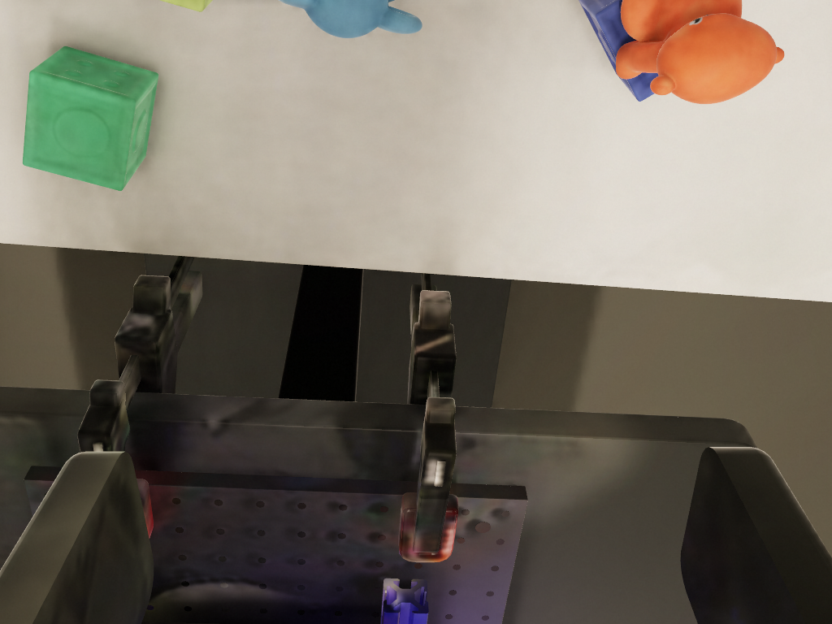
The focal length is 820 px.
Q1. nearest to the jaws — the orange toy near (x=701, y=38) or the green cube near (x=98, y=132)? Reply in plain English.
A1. closer: the orange toy

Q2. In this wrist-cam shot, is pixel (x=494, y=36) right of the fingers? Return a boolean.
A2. True

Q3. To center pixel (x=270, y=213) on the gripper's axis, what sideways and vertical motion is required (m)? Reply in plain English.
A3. The alignment correction needed for pixel (x=270, y=213) in the gripper frame is 0.094 m to the left and 0.127 m down.

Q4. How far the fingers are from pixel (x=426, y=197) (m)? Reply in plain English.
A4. About 0.430 m.

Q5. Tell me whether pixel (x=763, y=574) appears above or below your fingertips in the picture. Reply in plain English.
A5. Pixel (x=763, y=574) appears below the fingertips in the picture.

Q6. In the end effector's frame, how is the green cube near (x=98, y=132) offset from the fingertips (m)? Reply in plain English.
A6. It's 0.170 m to the left, 0.057 m down and 0.351 m forward.

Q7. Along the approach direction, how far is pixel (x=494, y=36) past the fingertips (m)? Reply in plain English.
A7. Roughly 0.408 m ahead of the tips.

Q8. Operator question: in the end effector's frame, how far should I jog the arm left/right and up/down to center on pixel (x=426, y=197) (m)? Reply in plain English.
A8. In gripper coordinates, pointing the fingers straight at pixel (x=426, y=197) calls for a shift of 0.007 m to the right and 0.116 m down.

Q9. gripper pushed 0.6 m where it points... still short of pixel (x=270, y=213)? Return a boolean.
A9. False

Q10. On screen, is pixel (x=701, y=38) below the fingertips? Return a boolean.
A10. False.

